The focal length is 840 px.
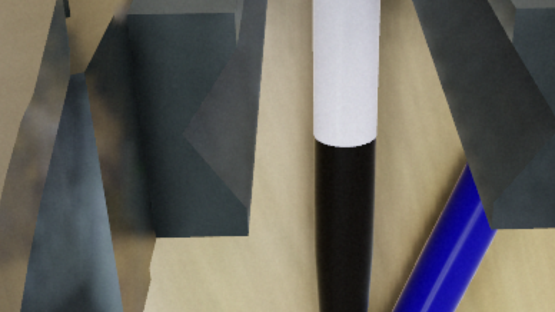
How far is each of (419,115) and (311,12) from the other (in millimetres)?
26

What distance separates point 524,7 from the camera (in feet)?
0.191

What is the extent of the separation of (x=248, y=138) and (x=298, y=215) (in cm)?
6.7

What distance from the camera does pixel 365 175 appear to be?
0.423ft

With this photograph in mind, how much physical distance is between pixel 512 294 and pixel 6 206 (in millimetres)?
138

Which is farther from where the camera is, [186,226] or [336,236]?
[336,236]

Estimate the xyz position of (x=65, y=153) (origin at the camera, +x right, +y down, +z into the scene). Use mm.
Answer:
(-12, 0, 49)

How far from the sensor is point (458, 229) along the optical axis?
0.447ft

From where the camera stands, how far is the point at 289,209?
141 mm

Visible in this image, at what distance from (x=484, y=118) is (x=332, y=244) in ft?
0.204

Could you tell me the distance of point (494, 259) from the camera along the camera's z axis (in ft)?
0.494

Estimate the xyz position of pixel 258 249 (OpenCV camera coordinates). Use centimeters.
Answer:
(-0.3, 1.6, 14.3)

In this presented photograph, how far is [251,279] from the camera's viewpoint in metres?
0.146

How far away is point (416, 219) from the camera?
145 millimetres

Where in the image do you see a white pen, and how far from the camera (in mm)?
[354, 32], 118 mm

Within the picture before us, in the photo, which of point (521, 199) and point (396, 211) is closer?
point (521, 199)

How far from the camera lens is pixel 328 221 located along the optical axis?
5.21 inches

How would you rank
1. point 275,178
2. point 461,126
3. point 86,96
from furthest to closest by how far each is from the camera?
point 275,178
point 461,126
point 86,96
